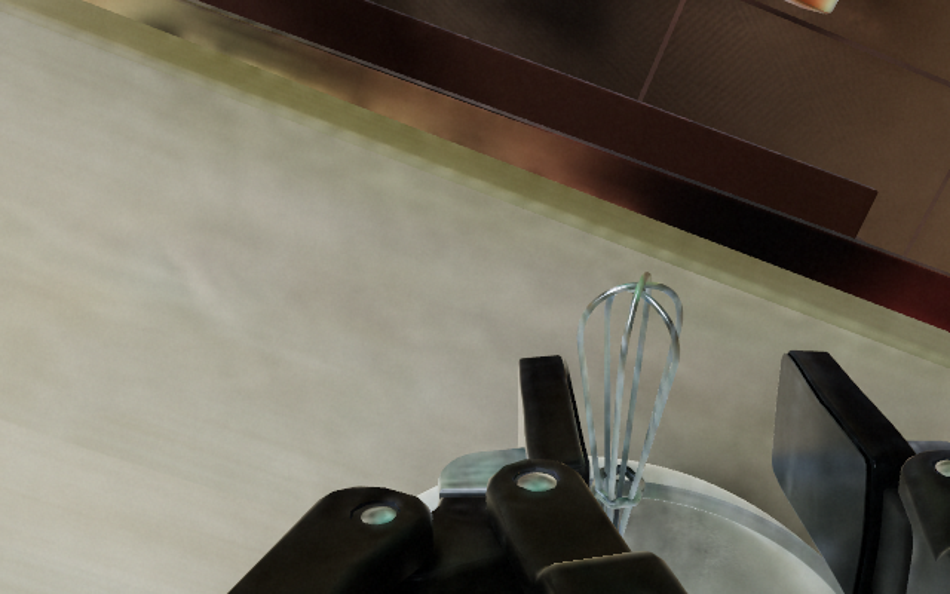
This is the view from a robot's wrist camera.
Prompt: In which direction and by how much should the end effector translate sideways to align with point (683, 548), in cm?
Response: right 2.1cm

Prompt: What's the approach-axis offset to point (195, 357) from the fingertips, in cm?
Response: 7.8cm

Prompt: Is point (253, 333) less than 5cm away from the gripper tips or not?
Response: no

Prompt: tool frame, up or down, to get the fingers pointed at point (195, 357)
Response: down

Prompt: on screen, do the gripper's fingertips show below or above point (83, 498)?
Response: above

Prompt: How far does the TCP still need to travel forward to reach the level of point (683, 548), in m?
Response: 0.064m

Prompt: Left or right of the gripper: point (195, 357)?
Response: left

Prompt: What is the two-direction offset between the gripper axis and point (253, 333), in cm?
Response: left 8.1cm, then down 1.7cm

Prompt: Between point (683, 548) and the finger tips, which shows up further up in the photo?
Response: the finger tips

